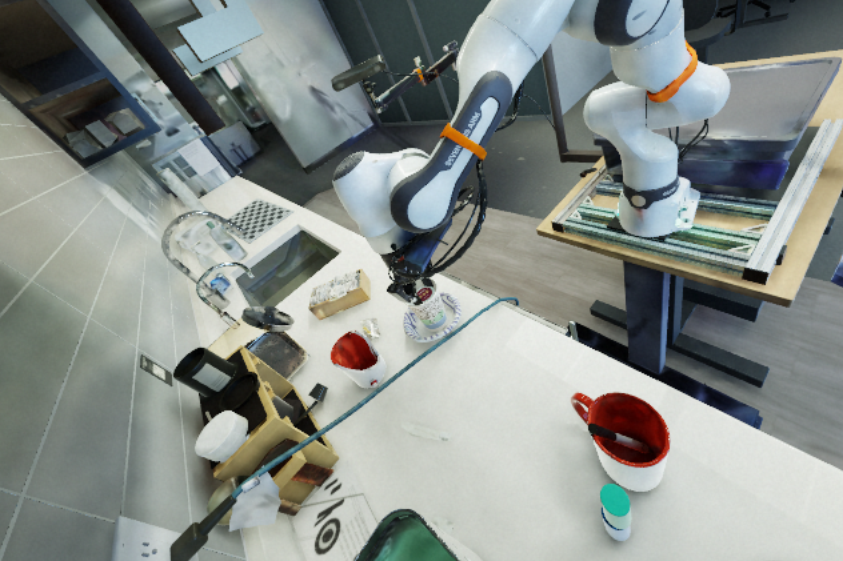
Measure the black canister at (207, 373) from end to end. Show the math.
Real size ≈ 10.4 cm
Edge pixels: (186, 355), (226, 388)
Apparent size = √((226 - 186)² + (388 - 355)²) = 52 px
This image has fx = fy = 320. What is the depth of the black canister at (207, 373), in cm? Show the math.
Distance = focal length × real size / apparent size = 320 × 10.4 / 52 = 64.0 cm
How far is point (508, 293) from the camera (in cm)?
190.0
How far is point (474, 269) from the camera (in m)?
2.166
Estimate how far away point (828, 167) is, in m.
0.842
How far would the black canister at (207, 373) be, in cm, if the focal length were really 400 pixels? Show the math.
Distance = focal length × real size / apparent size = 400 × 10.4 / 52 = 80.0 cm
